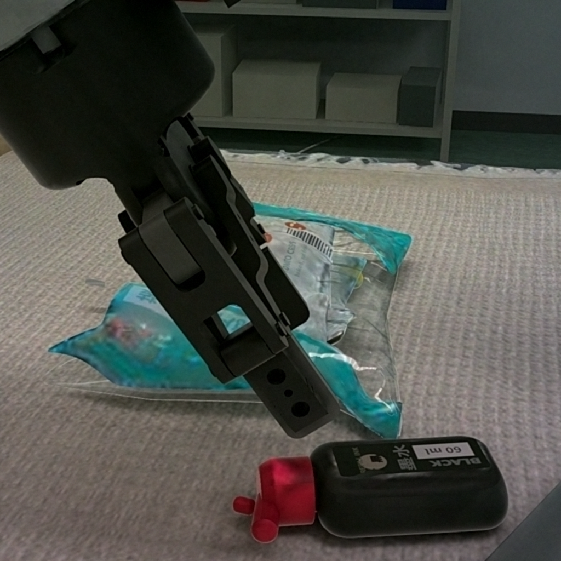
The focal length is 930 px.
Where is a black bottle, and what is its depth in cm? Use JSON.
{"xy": [441, 503], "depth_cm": 38.1}
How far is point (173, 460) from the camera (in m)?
0.446
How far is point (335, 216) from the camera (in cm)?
76.4
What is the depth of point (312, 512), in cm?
38.9
